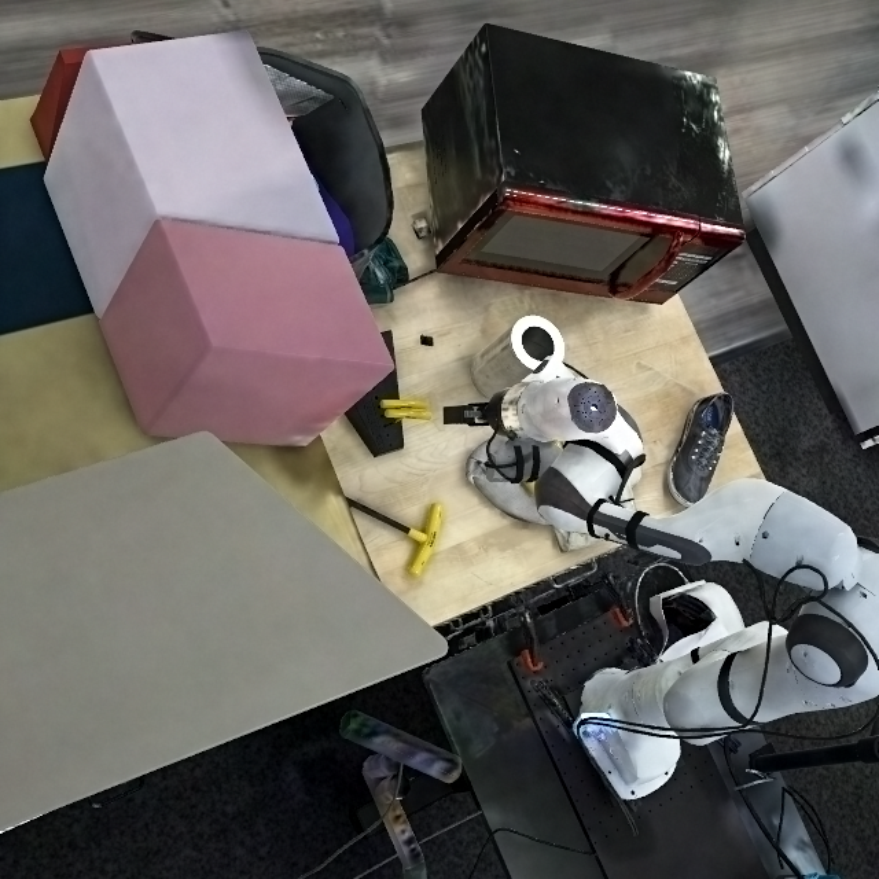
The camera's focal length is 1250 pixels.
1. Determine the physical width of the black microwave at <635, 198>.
About 1.8 ft, judging by the image.
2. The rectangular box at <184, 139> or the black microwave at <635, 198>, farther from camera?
The black microwave, it's more distant.
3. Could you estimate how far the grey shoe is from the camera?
7.5 ft.
